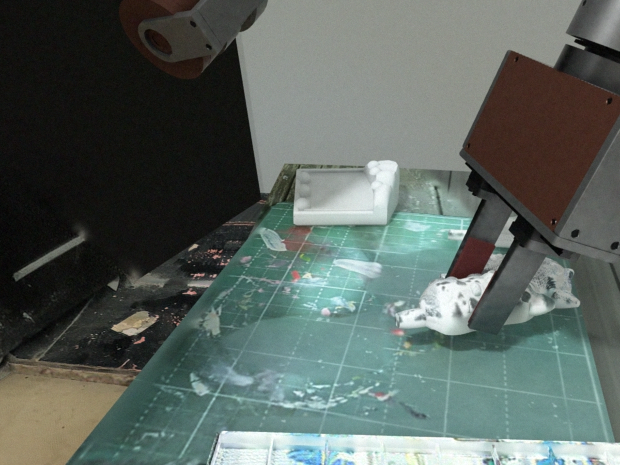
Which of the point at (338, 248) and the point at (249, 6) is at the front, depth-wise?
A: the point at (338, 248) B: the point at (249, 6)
B
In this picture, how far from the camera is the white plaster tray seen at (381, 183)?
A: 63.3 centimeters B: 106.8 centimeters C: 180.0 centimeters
A
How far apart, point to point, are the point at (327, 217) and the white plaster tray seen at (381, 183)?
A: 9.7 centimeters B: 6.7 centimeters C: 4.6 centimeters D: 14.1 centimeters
B
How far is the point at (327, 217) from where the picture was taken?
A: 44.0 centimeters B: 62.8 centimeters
B
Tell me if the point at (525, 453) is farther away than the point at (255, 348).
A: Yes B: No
B
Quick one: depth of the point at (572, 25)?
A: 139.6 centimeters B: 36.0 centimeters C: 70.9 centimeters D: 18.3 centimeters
B
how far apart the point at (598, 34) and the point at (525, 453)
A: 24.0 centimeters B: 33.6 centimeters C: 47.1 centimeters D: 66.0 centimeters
A
